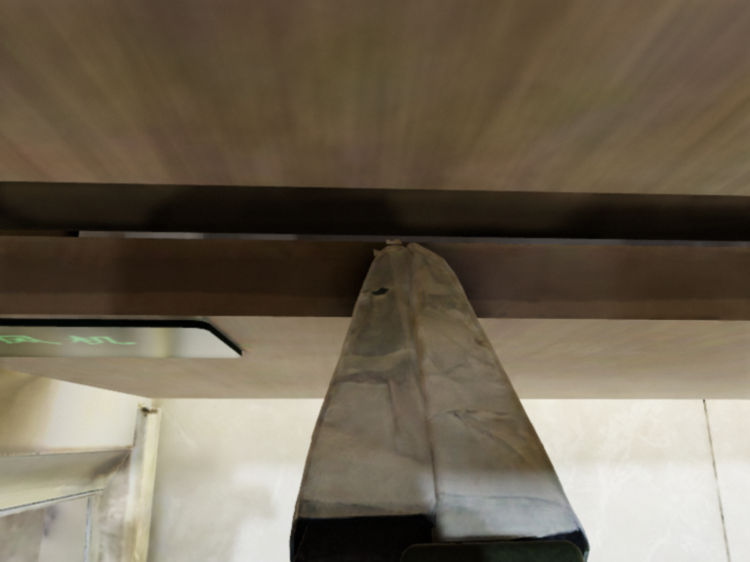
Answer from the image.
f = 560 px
Operator: how far ahead of the gripper tips is the point at (716, 360) along its axis
(Unit: inches)
Robot: Looks like 1.2in.
Operator: Side offset from my fingertips to the point at (537, 388) in inches?
Robot: Looks like 3.3in to the right.
Operator: my fingertips and the point at (697, 233): how far apart in inches?
Robot: 4.1in in a straight line.
Operator: Exercise: find the lateral displacement from the fingertips to the point at (716, 360). (Unit: inches)
Robot: Estimate: 4.4in to the right.
